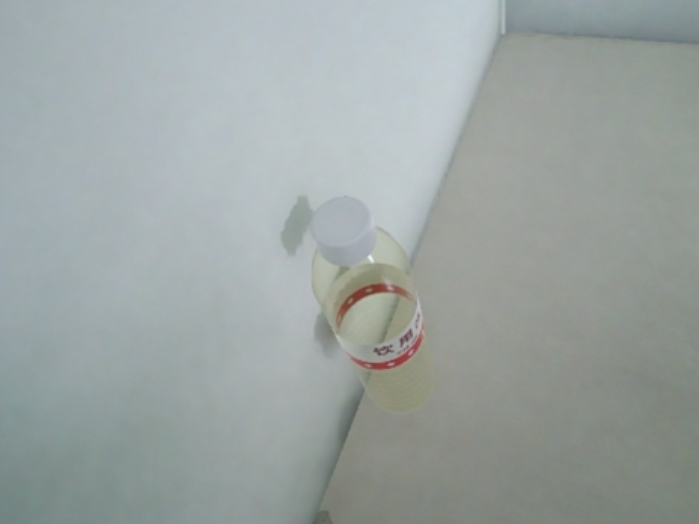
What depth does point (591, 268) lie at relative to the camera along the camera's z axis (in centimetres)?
49.1

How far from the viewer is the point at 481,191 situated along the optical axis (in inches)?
21.85

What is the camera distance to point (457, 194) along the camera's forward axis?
559mm

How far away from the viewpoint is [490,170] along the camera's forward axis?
22.28 inches

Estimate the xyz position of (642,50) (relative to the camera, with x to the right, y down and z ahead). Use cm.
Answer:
(29.4, -21.2, 60.6)

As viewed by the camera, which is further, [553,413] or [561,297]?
[561,297]

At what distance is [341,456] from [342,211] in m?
0.234

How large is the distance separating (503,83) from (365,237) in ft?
1.343

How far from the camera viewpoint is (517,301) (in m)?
0.489

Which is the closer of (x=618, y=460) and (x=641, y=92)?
(x=618, y=460)

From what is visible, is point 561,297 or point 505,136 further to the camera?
point 505,136

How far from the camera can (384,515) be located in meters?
0.422

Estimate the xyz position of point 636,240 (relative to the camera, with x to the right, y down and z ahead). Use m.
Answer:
(0.236, -0.018, 0.496)

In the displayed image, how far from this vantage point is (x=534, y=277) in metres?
0.497

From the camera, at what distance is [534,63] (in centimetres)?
62.9

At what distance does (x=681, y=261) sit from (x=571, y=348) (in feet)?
0.381

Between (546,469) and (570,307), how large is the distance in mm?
129
